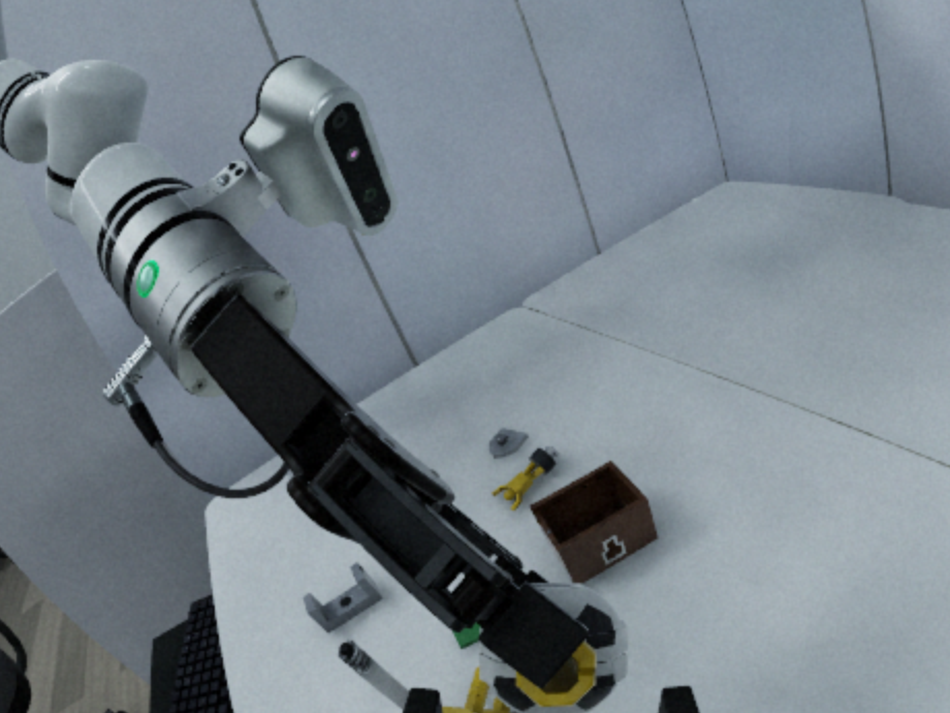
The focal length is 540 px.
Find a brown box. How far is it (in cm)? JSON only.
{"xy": [612, 507], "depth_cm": 45.4}
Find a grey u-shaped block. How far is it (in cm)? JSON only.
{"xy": [366, 596], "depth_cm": 43.6}
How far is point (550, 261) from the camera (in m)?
0.938
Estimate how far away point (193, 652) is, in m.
0.530
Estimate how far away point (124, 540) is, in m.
0.824
